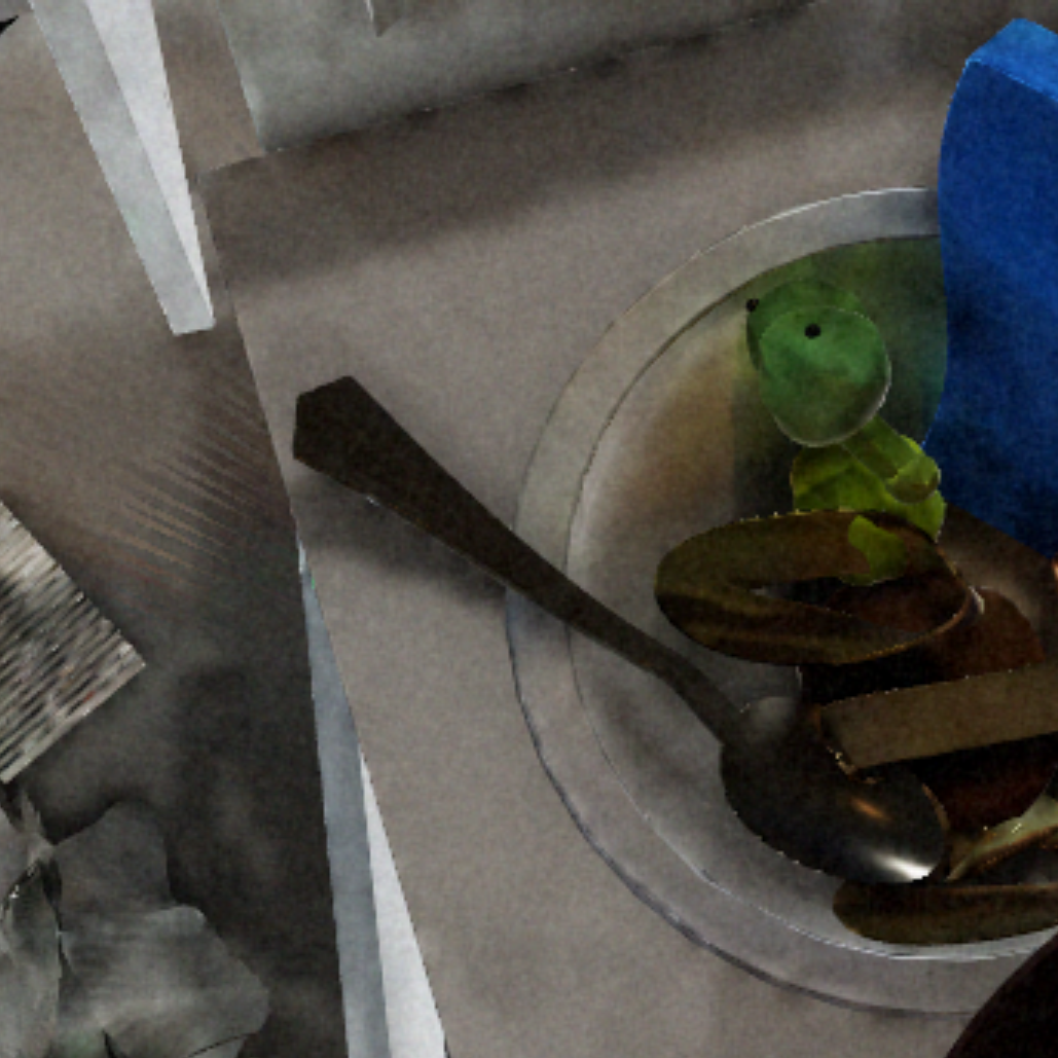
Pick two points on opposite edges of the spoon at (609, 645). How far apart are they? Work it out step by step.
Actual span ~ 15.0 cm
Edges: (296, 425), (931, 872)
Apparent span = sqrt((931 - 296)**2 + (872 - 425)**2) = 777 px
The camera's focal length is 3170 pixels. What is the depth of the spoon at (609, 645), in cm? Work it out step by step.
Distance = focal length * actual span / apparent span = 3170 * 15.0 / 777 = 61.2 cm
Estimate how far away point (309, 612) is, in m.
0.700
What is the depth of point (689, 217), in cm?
62.3
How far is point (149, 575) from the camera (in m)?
1.073
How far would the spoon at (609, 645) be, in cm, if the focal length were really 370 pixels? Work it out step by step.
Distance = focal length * actual span / apparent span = 370 * 15.0 / 777 = 7.1 cm
